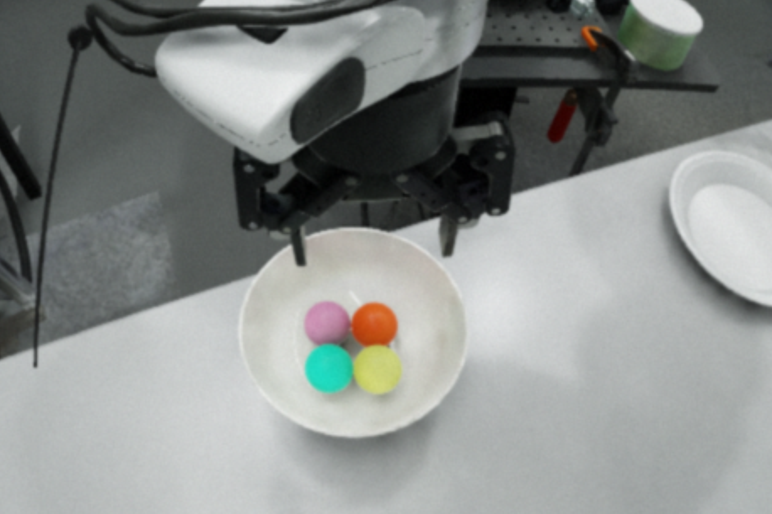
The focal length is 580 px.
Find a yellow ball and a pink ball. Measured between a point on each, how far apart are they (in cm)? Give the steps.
Yellow ball: pixel (383, 374), depth ≈ 44.7 cm
Pink ball: pixel (334, 326), depth ≈ 46.3 cm
Gap across the image ≈ 5.5 cm
Depth gap = 46.3 − 44.7 = 1.6 cm
Distance = √(gap across the image² + depth gap²) = √(5.5² + 1.6²) = 5.7 cm
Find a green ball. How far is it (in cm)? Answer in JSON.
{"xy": [331, 359], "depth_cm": 44.4}
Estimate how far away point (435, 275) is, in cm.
47.9
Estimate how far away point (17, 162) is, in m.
1.28
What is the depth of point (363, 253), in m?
0.50
